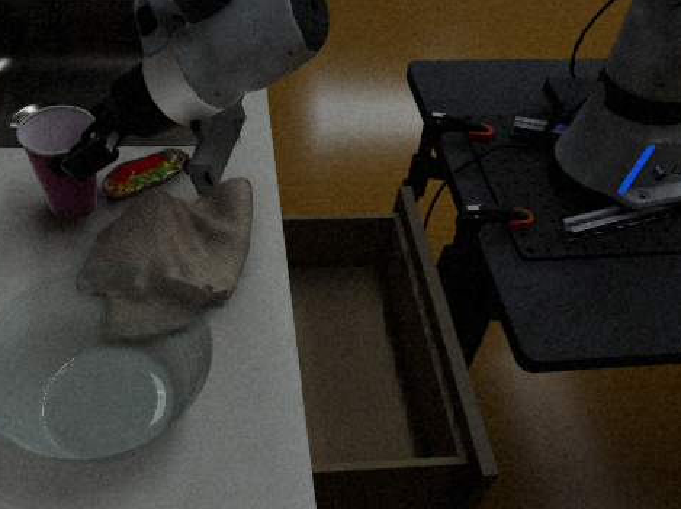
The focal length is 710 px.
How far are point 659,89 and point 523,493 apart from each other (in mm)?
1047

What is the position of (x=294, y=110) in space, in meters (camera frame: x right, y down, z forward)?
(-0.170, -0.503, 2.467)

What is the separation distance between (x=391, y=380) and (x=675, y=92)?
0.488 meters

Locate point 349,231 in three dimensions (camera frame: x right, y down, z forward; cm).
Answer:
(0.9, -3.3, 101.1)

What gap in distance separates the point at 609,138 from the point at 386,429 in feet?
1.512

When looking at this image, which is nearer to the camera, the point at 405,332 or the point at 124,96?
the point at 124,96

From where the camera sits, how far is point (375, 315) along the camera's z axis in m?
1.013

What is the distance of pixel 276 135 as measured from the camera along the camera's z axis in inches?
93.08

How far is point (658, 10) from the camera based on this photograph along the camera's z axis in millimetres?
816

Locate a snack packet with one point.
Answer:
[166, 163]

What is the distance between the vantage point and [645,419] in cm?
178.3

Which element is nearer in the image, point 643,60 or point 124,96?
point 124,96

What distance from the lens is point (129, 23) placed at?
1232mm

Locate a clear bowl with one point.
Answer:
(112, 335)

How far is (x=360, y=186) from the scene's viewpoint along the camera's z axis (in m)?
2.239

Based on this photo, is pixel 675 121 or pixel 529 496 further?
pixel 529 496

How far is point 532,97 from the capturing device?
117.7cm

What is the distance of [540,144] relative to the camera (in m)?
1.078

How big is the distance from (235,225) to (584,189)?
1.572 ft
